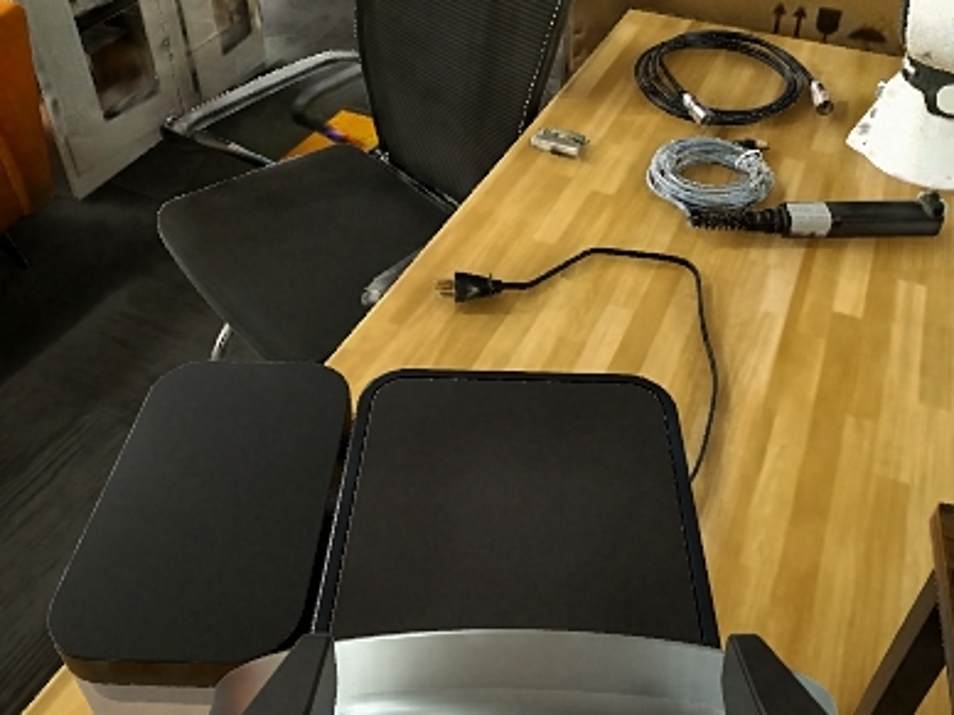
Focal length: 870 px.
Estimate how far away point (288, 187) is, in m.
1.407
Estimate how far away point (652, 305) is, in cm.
83.8
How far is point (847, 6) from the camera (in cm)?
132.7
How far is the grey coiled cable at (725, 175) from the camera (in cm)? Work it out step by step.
Physical size ≈ 14.3 cm
Opposite edges: (651, 175), (773, 175)
Size in pixels = 773 − 651 = 122 px
Depth = focal length × physical size / size in pixels = 870 × 14.3 / 122 = 102.0 cm
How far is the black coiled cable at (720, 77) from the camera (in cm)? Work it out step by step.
Physical size ≈ 24.6 cm
Opposite edges: (637, 82), (808, 72)
Size in pixels = √((808 − 637)² + (82 − 72)²) = 171 px
Depth = focal length × physical size / size in pixels = 870 × 24.6 / 171 = 125.2 cm
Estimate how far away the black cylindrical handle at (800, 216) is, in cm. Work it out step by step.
Physical size ≈ 26.8 cm
Opposite edges: (686, 219), (944, 214)
Size in pixels = √((944 − 686)² + (219 − 214)²) = 258 px
Depth = focal length × physical size / size in pixels = 870 × 26.8 / 258 = 90.4 cm
